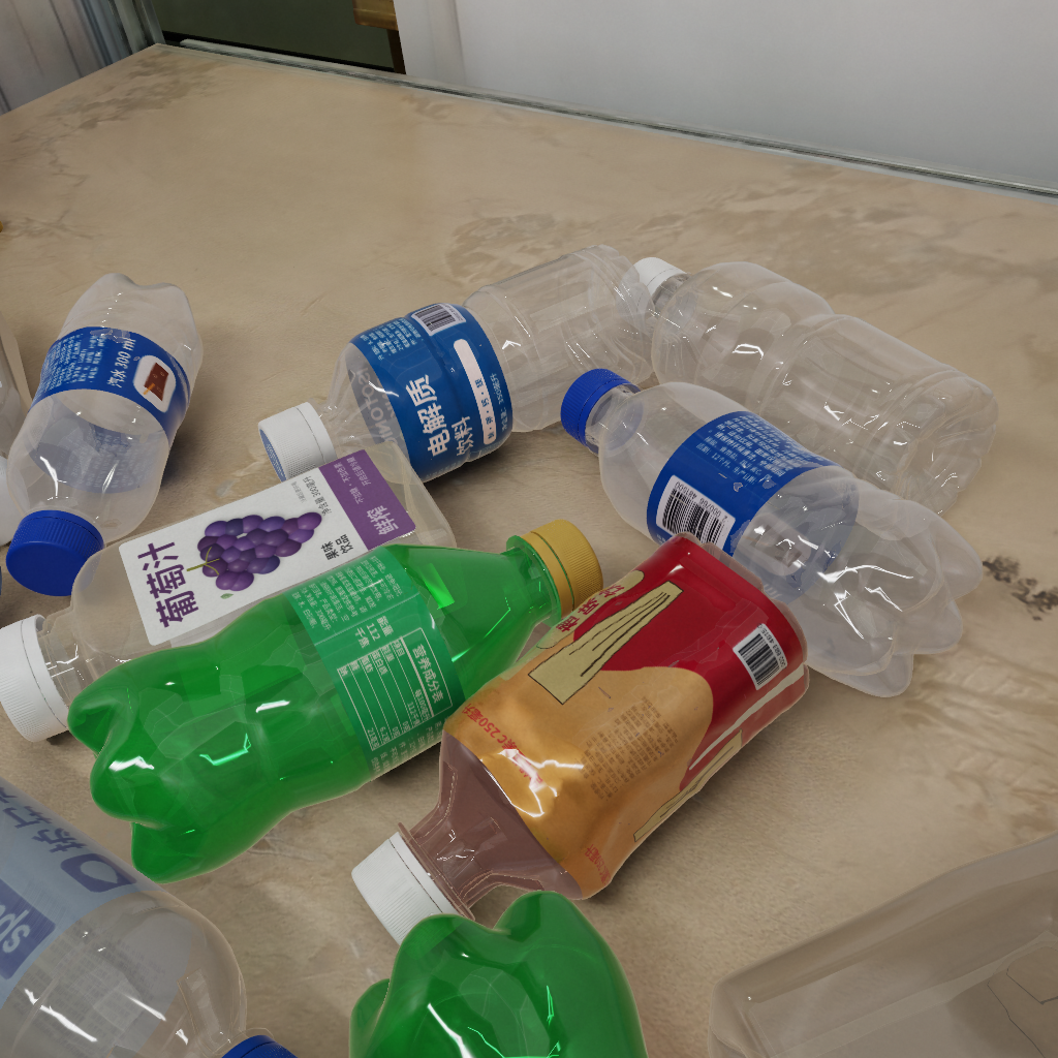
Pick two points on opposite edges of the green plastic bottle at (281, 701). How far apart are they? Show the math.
Actual span ≈ 14.6 cm
Endpoints: (97, 806), (551, 549)
Span in the image = sqrt((551 - 97)^2 + (806 - 549)^2) = 522 px
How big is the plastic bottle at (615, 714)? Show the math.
Actual span ≈ 11.8 cm
Endpoints: (428, 896), (758, 577)
Span in the image = sqrt((758 - 428)^2 + (896 - 577)^2) = 459 px
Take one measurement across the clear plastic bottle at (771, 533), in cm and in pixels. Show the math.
Actual span ≈ 15.4 cm
Endpoints: (578, 426), (960, 638)
Span in the image = sqrt((960 - 578)^2 + (638 - 426)^2) = 437 px
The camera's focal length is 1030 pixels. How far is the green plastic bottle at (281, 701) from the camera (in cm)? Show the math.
Distance from the camera = focal length * actual span / span in the image = 1030 * 14.6 / 522 = 28.8 cm
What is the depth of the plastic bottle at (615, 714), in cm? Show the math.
Distance from the camera = focal length * actual span / span in the image = 1030 * 11.8 / 459 = 26.5 cm
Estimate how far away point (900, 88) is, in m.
0.626
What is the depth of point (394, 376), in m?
0.377
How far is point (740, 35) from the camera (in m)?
0.668
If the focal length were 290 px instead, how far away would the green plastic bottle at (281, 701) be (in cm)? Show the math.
Distance from the camera = focal length * actual span / span in the image = 290 * 14.6 / 522 = 8.1 cm
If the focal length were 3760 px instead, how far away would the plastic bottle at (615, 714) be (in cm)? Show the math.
Distance from the camera = focal length * actual span / span in the image = 3760 * 11.8 / 459 = 96.7 cm
